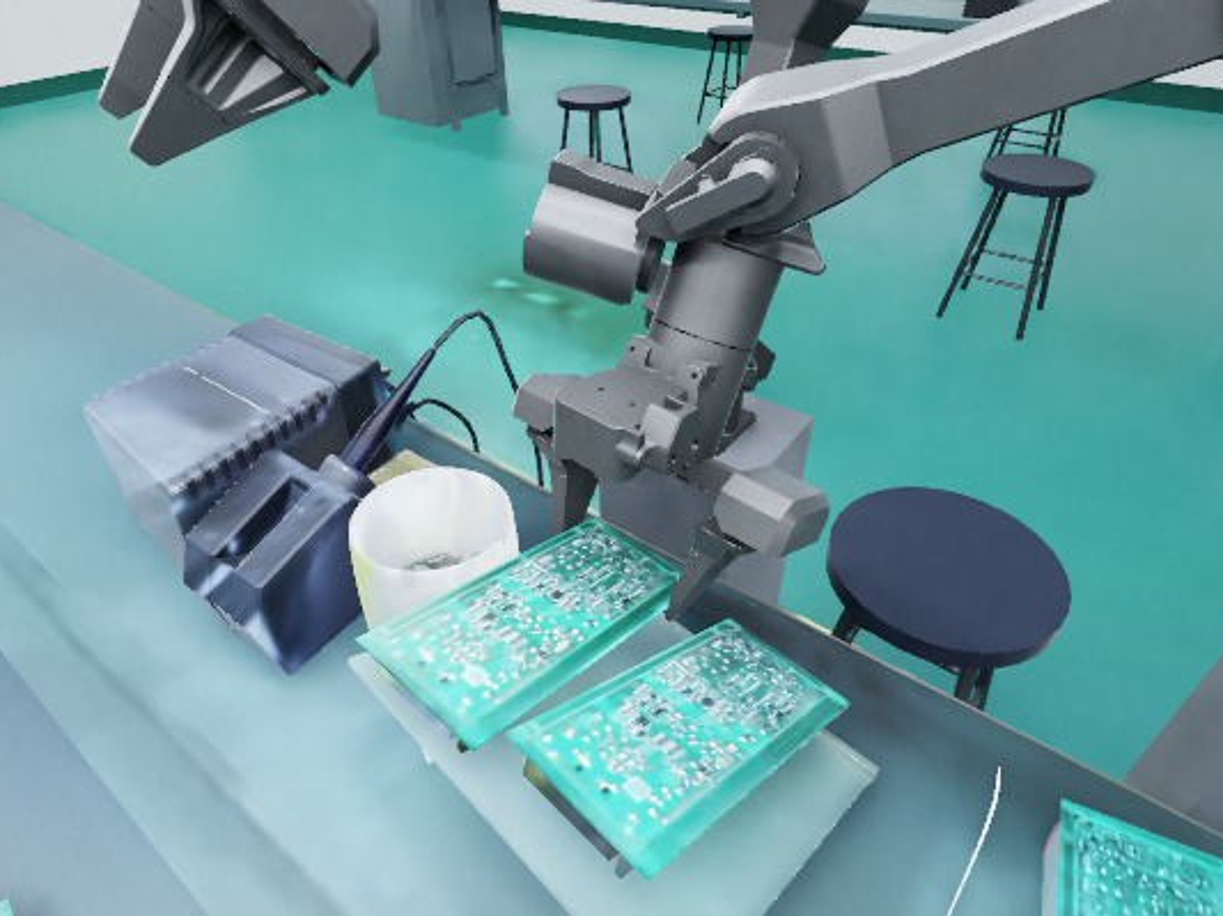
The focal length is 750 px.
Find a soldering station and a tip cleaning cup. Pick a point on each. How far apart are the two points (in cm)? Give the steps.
Soldering station: at (276, 393), depth ≈ 53.4 cm
Tip cleaning cup: at (411, 513), depth ≈ 49.4 cm
Difference in the image plane ≈ 13.4 cm
Depth difference = 53.4 − 49.4 = 4.0 cm
Total distance = √(difference in the image plane² + depth difference²) = √(13.4² + 4.0²) = 14.0 cm
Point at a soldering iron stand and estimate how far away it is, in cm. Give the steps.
Position in the image: (260, 563)
Edges: (224, 627), (366, 475)
Span in pixels = √((366 − 224)² + (627 − 475)²) = 208 px
Actual span ≈ 13.1 cm
Distance from the camera = focal length × actual span / span in pixels = 750 × 13.1 / 208 = 47.2 cm
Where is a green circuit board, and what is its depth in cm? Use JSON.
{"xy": [524, 632], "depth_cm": 38.3}
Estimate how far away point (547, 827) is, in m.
0.318
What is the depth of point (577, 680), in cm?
40.8
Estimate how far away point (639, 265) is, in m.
0.379
